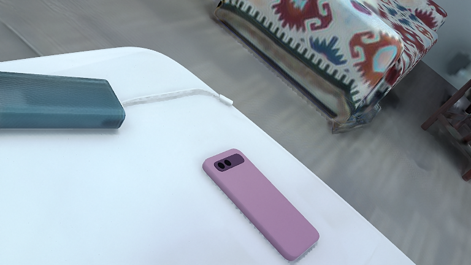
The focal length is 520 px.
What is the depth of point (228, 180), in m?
0.627
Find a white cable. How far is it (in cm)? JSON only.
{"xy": [223, 99], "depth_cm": 77.5}
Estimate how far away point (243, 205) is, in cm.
60.8
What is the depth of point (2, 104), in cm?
49.9
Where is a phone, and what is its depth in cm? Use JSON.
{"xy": [254, 195], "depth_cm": 63.2}
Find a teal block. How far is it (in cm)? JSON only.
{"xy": [39, 110], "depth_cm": 52.1}
